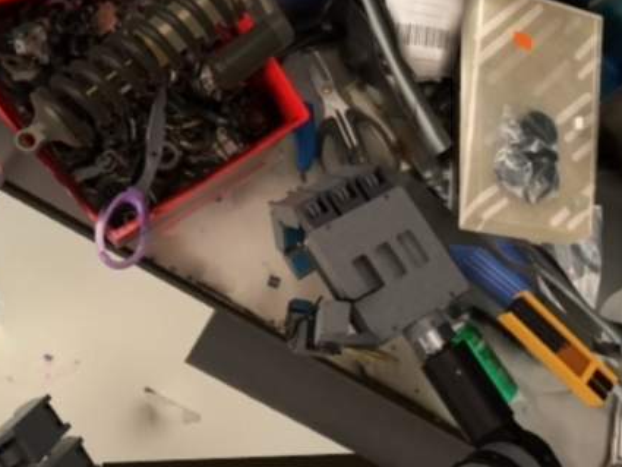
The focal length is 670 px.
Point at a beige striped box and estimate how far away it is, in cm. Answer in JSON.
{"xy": [558, 41], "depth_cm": 71.4}
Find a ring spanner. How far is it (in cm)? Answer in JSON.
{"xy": [618, 445], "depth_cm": 83.4}
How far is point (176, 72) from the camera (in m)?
0.644
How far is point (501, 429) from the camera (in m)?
0.560
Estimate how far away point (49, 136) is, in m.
0.564
